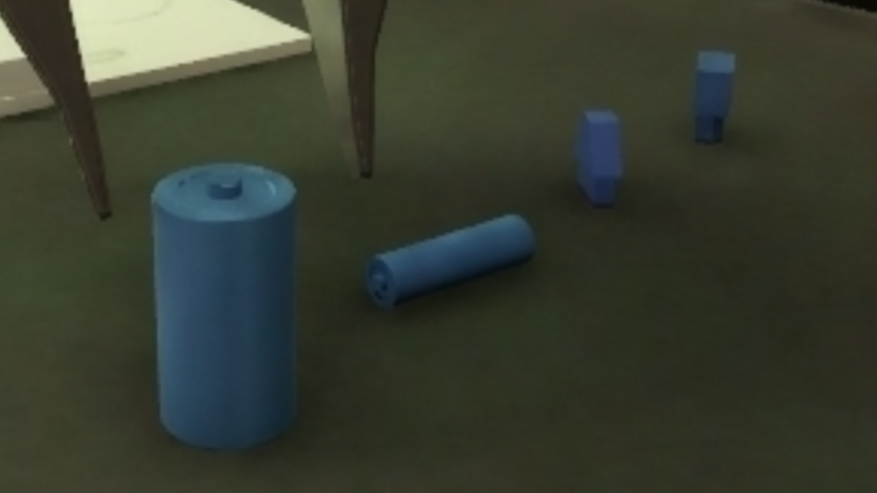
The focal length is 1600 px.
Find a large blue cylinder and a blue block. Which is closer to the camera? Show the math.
Large blue cylinder: pixel (213, 255), depth ≈ 35.0 cm
Blue block: pixel (715, 113), depth ≈ 53.7 cm
Comparison: 35.0 < 53.7
Closer: large blue cylinder
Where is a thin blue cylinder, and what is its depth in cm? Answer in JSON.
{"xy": [427, 267], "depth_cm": 43.1}
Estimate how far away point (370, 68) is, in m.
0.362
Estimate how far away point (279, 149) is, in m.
0.541
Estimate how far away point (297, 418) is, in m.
0.381
